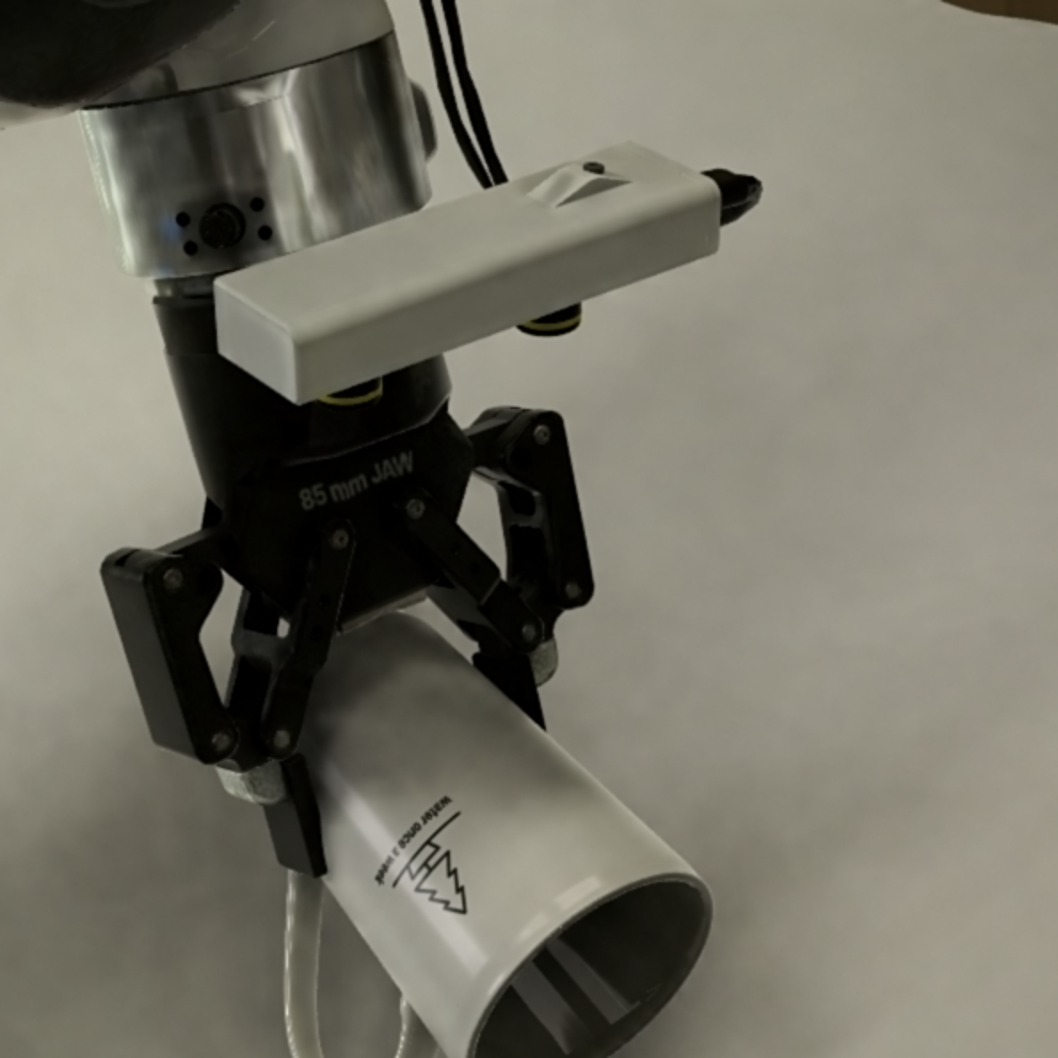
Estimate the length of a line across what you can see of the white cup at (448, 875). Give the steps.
Physical span ≈ 11.7 cm
Edge pixels: (289, 1048), (565, 750)
Span in pixels = √((565 - 289)² + (1048 - 750)²) = 406 px
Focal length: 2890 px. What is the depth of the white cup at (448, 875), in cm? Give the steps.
Depth = focal length × physical span / span in pixels = 2890 × 11.7 / 406 = 83.3 cm
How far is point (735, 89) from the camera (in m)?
1.083
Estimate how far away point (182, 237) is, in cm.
74.7
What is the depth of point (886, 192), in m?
1.044
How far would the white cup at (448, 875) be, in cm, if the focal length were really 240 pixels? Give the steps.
Depth = focal length × physical span / span in pixels = 240 × 11.7 / 406 = 6.9 cm
